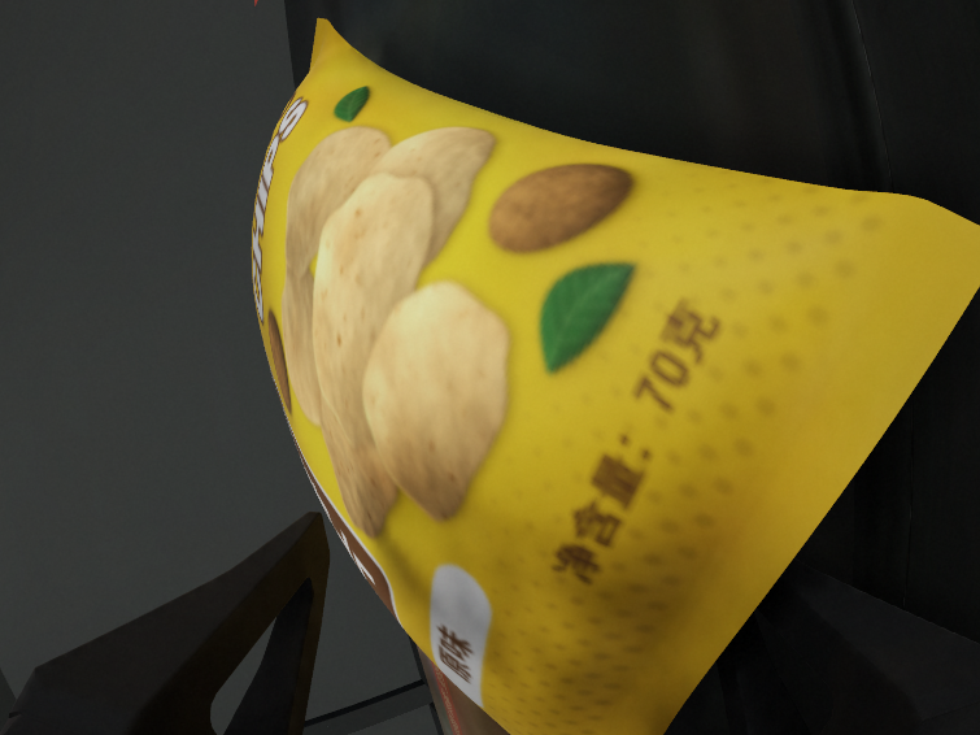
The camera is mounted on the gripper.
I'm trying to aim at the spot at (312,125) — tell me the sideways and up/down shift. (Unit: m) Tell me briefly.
Move 0.052 m left and 0.078 m up.
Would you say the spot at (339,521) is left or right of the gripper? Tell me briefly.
The answer is left.
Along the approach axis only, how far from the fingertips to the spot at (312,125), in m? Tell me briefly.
0.063 m more.
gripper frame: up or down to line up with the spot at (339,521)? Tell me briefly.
It's down.
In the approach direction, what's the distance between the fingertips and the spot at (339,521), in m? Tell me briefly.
Something like 0.026 m.
